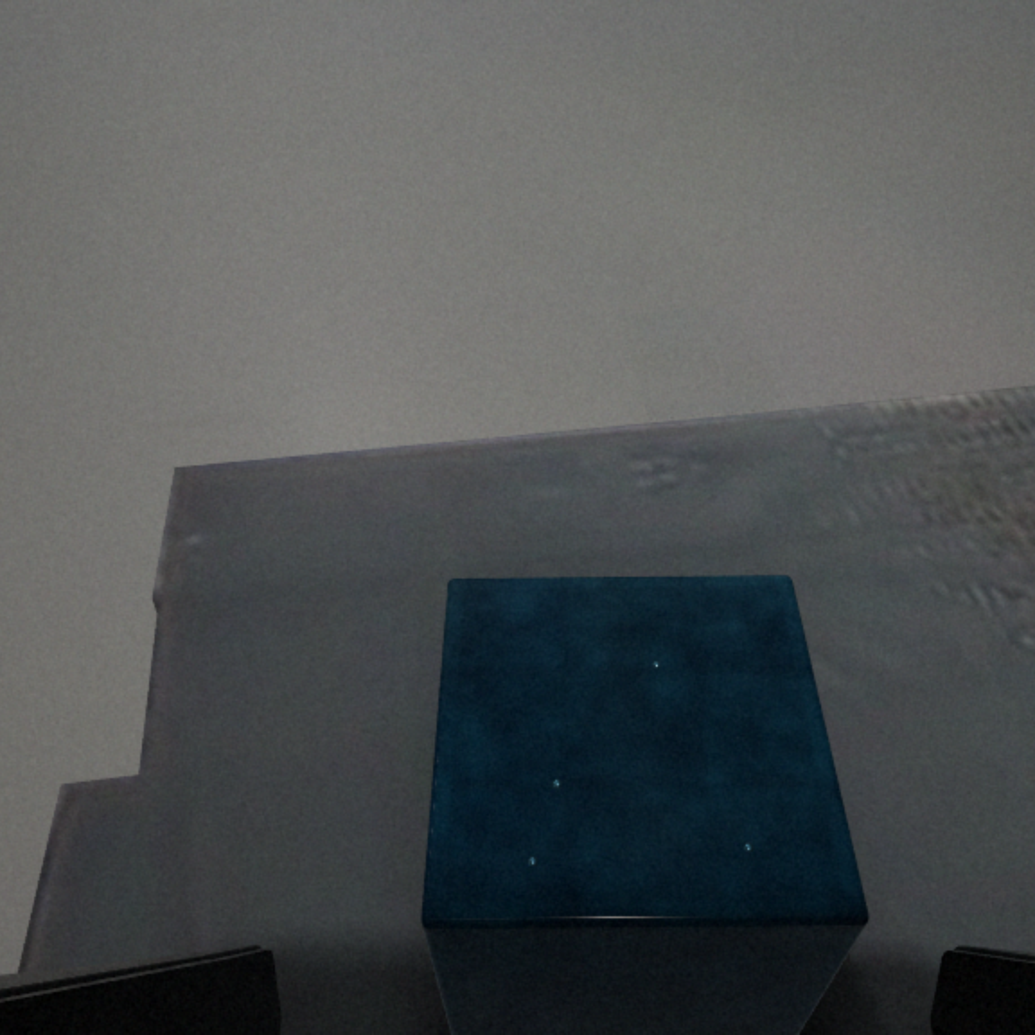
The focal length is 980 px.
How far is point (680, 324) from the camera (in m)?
0.311
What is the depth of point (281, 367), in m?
0.298
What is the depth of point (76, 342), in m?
0.308
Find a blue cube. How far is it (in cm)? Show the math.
Location: (572, 807)
Edges: (429, 805), (844, 805)
Apparent size = 844 - 429 = 415 px
Actual size ≈ 5.8 cm
Distance from the camera = focal length · actual size / apparent size = 980 · 5.8 / 415 = 13.7 cm
